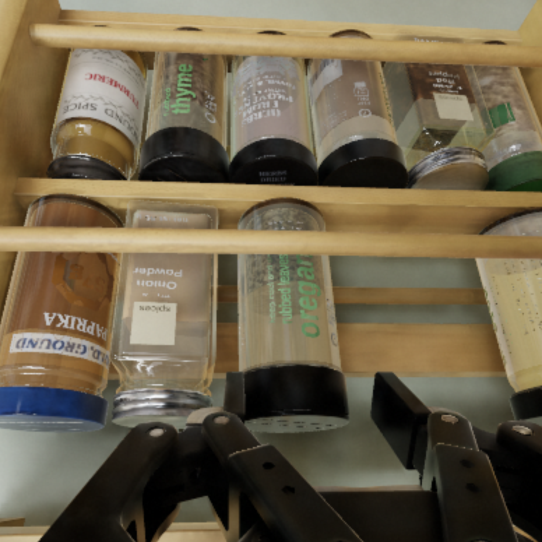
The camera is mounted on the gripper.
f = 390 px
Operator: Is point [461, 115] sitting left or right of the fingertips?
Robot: right
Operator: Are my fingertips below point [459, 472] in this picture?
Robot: no
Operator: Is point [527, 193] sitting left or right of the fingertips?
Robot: right
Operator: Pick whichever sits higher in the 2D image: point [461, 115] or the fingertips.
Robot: point [461, 115]
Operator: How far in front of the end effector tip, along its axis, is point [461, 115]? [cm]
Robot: 8.8
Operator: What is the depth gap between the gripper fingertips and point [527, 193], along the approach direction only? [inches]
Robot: 2.4
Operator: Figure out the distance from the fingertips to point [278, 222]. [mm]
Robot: 79
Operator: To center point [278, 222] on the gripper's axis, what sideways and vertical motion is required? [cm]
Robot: left: 0.9, up: 6.8
